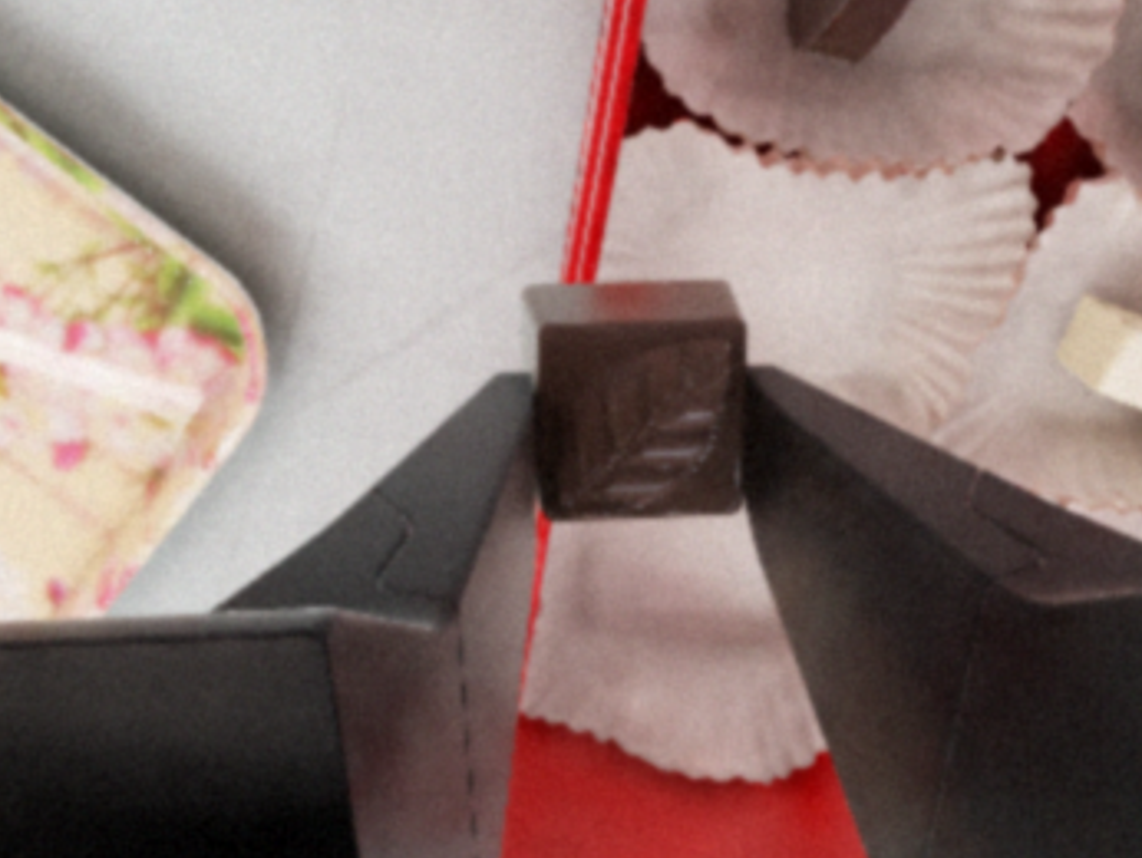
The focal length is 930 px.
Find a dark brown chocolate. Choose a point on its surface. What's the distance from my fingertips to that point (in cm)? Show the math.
Where the fingertips would meet: at (616, 411), depth ≈ 11.0 cm
Dark brown chocolate: at (605, 437), depth ≈ 9.8 cm
Forward = object depth - fingertip depth = 9.8 - 11.0 = -1.2 cm
Right of the fingertips ≈ -0.2 cm
Down from the fingertips ≈ 0.2 cm
Distance = sqrt(forward^2 + right^2 + down^2) = sqrt((-1.2)^2 + (-0.2)^2 + 0.2^2) = 1.2 cm
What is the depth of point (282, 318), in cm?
20.0
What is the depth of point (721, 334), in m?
0.099
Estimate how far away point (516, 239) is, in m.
0.195
